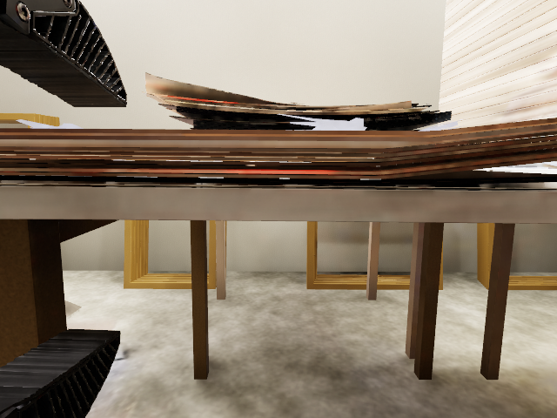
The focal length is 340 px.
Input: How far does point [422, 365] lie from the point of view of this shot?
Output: 132.1 cm
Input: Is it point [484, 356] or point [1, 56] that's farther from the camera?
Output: point [484, 356]
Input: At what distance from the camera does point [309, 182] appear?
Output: 20.0 cm
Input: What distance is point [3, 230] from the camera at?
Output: 33.1 cm
